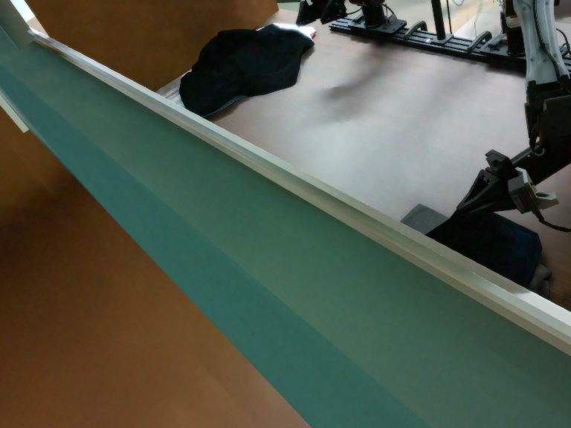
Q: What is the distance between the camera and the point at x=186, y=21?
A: It's about 1.88 meters away.
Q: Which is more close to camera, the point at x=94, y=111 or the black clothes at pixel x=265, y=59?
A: Should be the point at x=94, y=111.
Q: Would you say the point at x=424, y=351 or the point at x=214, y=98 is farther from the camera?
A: The point at x=214, y=98 is further.
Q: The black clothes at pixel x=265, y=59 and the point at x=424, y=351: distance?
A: Estimated: 1.42 meters.
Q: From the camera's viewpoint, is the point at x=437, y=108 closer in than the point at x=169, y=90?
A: Yes
